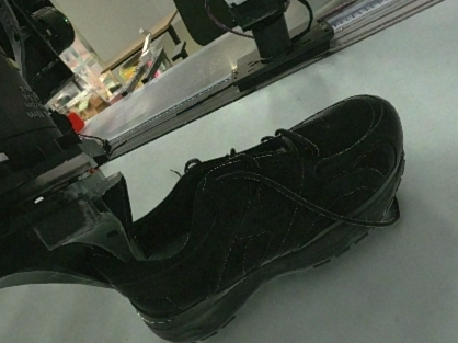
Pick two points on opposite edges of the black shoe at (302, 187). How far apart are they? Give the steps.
Physical size ≈ 24.0 cm
Edge pixels: (128, 298), (401, 125)
Apparent size = √((401 − 128)² + (298 − 125)²) = 323 px
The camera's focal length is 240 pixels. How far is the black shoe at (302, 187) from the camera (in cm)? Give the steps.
Distance = focal length × physical size ÷ apparent size = 240 × 24.0 ÷ 323 = 17.8 cm
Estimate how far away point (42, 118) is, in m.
0.112
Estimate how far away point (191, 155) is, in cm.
46.8
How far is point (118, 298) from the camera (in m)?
0.328
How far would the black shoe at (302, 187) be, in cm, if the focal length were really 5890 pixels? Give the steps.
Distance = focal length × physical size ÷ apparent size = 5890 × 24.0 ÷ 323 = 437.6 cm
